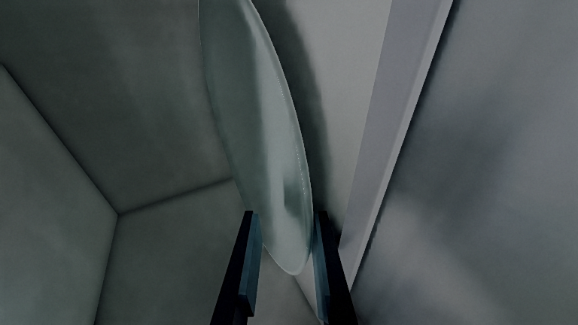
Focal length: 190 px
What depth does the camera see the glass turntable near (246,132) at?
=> 16.8 centimetres
What depth does the camera see the surface at (164,93) at?
=> 25.4 centimetres
What depth does the camera see the surface at (354,86) at?
=> 6.9 centimetres
What depth does the camera see the surface at (263,44) at?
=> 7.8 centimetres
What depth does the camera see the surface at (142,22) at?
=> 21.3 centimetres
